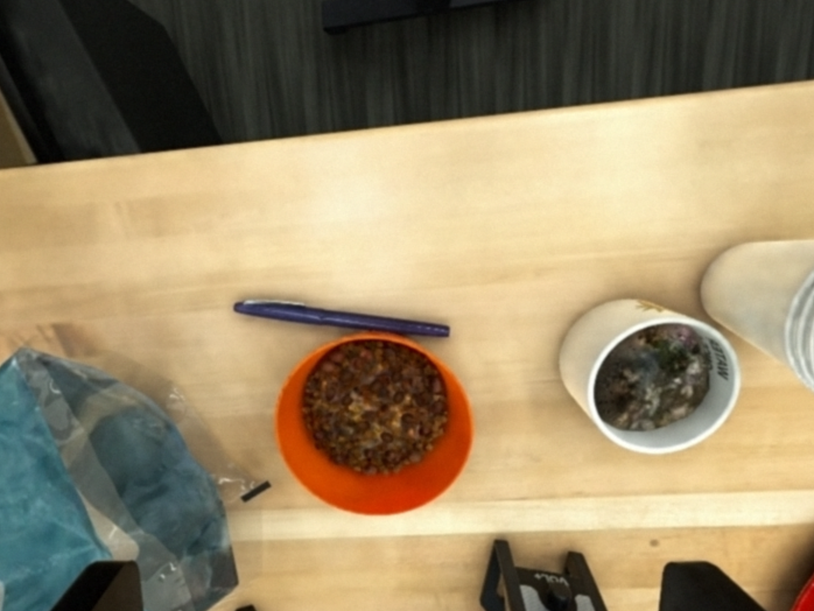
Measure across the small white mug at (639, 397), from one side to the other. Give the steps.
Real span ≈ 8.0 cm
Edge pixels: (622, 446), (672, 311)
Apparent span = sqrt((672 - 622)^2 + (446 - 311)^2) = 144 px
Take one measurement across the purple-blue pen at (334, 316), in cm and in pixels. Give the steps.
Real span ≈ 14.2 cm
Edge pixels: (234, 304), (450, 331)
Apparent span = sqrt((450 - 234)^2 + (331 - 304)^2) = 218 px
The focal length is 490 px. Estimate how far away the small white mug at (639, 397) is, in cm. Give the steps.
Distance = focal length * real span / apparent span = 490 * 8.0 / 144 = 27.2 cm
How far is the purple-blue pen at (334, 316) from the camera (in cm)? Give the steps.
Distance = focal length * real span / apparent span = 490 * 14.2 / 218 = 31.9 cm
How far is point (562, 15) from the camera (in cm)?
115.6
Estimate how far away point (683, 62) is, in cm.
115.7
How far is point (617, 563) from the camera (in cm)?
36.2
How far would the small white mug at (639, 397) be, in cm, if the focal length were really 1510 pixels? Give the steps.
Distance = focal length * real span / apparent span = 1510 * 8.0 / 144 = 83.9 cm
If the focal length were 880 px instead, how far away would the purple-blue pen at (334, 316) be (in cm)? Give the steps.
Distance = focal length * real span / apparent span = 880 * 14.2 / 218 = 57.3 cm
